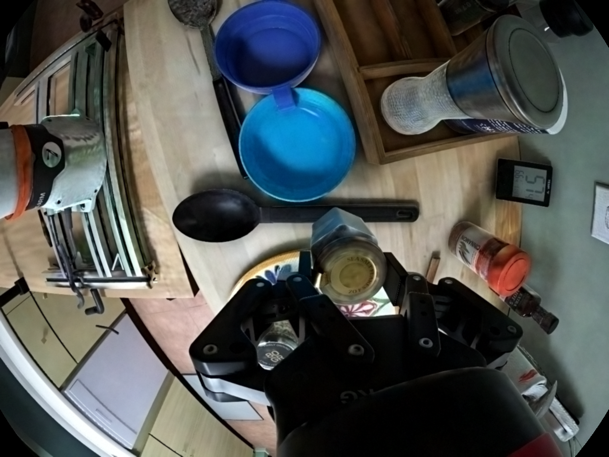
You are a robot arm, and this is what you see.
how far is the salt grinder at pixel (399,103) from the spot at (479,101) in real life Answer: 11.2 cm
how far is the black spoon at pixel (217,209) from the spot at (392,429) in real life Answer: 29.0 cm
how far is the light blue bowl at pixel (323,154) from the dark blue bowl at pixel (250,48) in real life Answer: 15.8 cm
how far is the spot at (250,195) from the spot at (221,269) in real life Answer: 11.2 cm
how far is the spot at (160,300) from the spot at (473,101) in real life Answer: 180.1 cm
